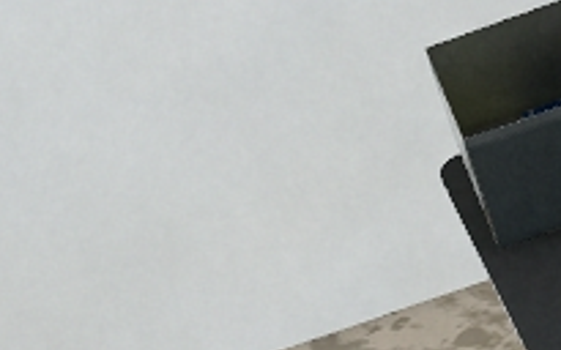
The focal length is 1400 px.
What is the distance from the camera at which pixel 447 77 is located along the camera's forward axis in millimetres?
2703

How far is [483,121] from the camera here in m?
2.756

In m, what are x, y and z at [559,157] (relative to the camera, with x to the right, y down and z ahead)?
(0.456, -0.029, 2.334)

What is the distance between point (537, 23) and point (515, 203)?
0.451 metres

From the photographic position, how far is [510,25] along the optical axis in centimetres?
266.2

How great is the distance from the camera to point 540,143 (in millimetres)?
2318

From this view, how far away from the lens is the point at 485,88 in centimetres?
272.2

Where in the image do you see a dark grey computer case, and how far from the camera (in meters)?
(532, 91), 2.733 meters

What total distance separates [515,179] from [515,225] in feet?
0.297

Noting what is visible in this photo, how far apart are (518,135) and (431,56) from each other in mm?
416

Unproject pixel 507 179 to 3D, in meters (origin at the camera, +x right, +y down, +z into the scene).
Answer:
(0.375, 0.007, 2.346)

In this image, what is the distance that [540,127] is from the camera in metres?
2.303

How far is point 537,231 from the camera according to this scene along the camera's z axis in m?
2.401

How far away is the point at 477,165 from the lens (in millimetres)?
2328

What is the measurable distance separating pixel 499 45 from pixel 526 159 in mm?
411
